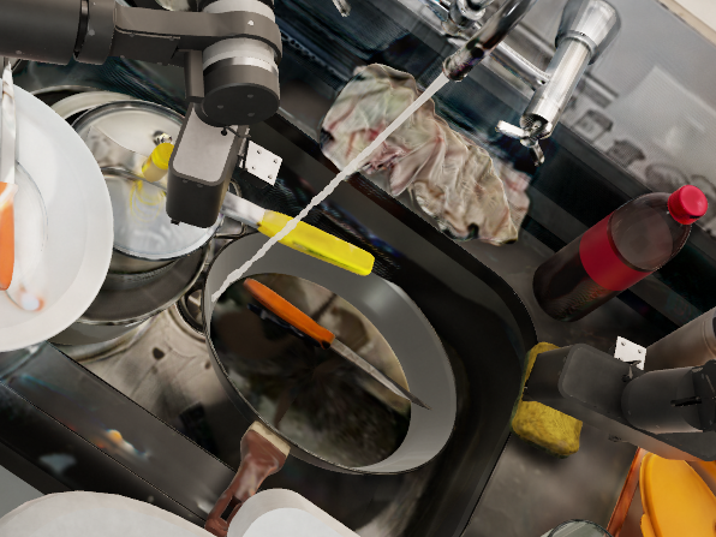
Q1. distance camera the bottle at pixel (596, 274)
A1. ~1.70 metres

Q2. distance camera the curved spout at pixel (458, 67)
A2. ~1.36 metres

Q3. distance camera the orange knife at pixel (3, 210)
A3. ~1.52 metres

Q4. distance camera the surface at (329, 473)
A4. ~1.80 metres

Q5. distance camera the chrome wall tap at pixel (578, 49)
A5. ~1.59 metres

Q6. distance camera the surface at (177, 83)
A6. ~1.78 metres

Q7. What's the depth of the surface at (231, 427) in this frame?
A7. ~1.78 metres

Q8. Can you tell how far the surface at (16, 298) is from the camera?
A8. ~1.50 metres

